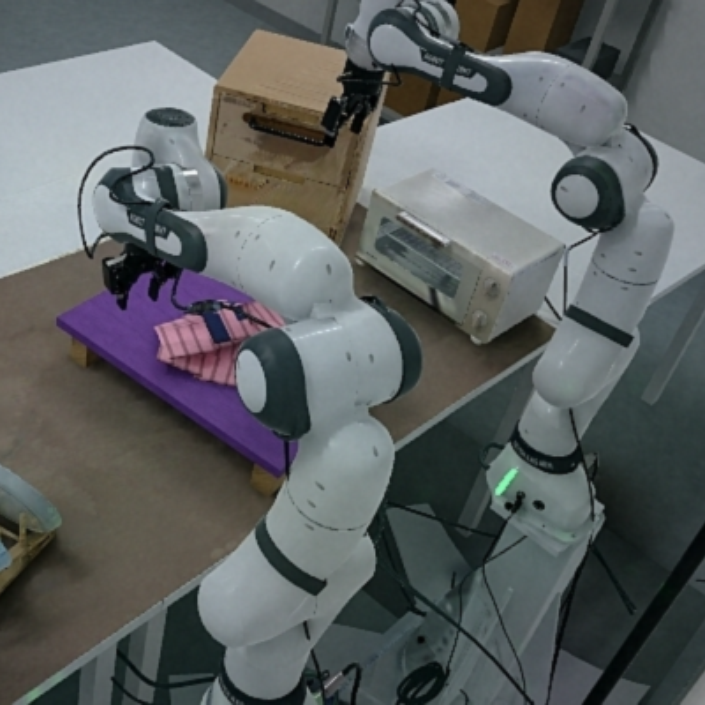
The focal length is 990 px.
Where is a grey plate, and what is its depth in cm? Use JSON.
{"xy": [13, 489], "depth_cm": 136.9}
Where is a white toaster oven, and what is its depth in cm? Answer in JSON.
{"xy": [437, 263], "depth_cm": 206.2}
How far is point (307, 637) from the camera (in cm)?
129.8
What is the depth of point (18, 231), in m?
2.14
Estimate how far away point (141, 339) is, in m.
1.77
